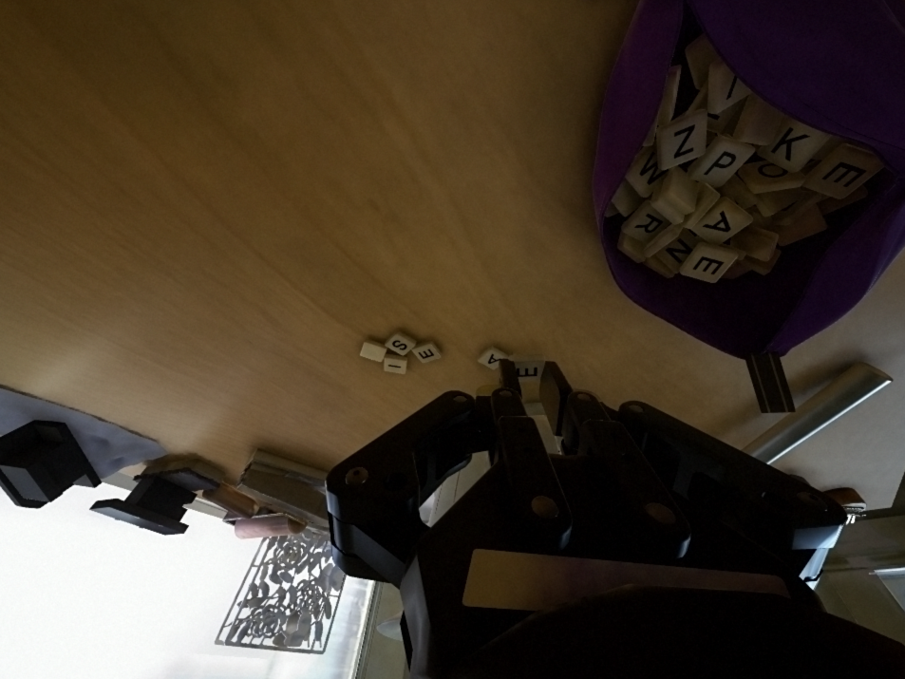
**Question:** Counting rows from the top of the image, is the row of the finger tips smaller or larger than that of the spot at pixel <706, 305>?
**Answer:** larger

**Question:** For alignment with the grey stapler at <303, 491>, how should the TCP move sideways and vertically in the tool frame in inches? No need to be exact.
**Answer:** left: 10, down: 9

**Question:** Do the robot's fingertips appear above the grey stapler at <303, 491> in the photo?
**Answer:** yes

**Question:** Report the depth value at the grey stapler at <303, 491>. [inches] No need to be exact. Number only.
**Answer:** 16

